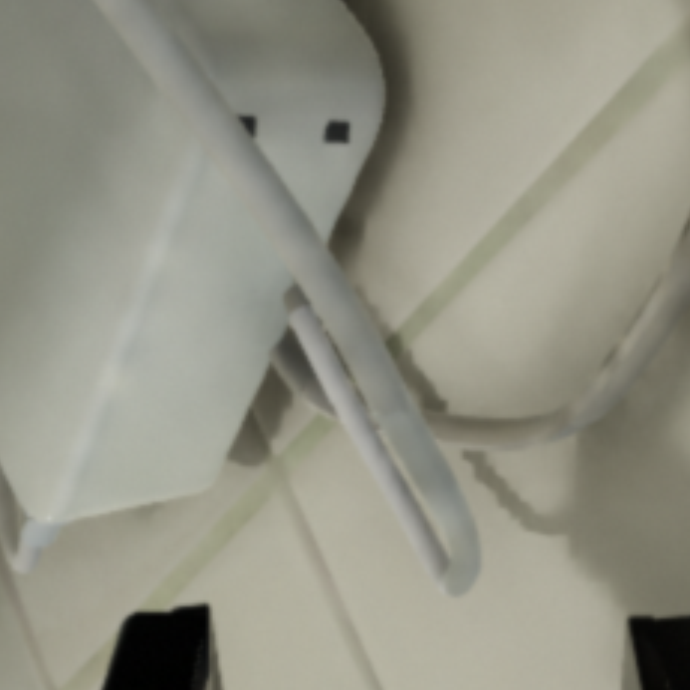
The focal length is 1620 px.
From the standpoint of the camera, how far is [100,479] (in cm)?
21.1

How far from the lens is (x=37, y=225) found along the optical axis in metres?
0.203

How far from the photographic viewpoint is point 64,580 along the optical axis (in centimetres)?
30.3

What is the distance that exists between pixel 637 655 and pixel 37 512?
0.109m

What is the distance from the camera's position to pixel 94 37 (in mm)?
185

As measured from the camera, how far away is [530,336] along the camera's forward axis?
0.180 metres

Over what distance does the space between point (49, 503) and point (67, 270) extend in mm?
32

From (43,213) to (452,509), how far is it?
3.32 inches

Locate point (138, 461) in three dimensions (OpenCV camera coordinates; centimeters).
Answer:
(-2.6, 1.5, 21.3)

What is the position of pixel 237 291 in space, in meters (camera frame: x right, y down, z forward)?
(-0.013, -0.006, 0.195)

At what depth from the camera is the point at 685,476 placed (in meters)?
0.165

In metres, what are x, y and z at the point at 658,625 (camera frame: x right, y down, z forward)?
(0.025, 0.022, 0.129)

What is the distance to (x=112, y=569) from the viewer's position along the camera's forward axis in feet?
0.934

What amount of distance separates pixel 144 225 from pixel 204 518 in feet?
0.267

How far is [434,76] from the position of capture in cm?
18.4

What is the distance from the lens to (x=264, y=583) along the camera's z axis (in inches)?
9.55
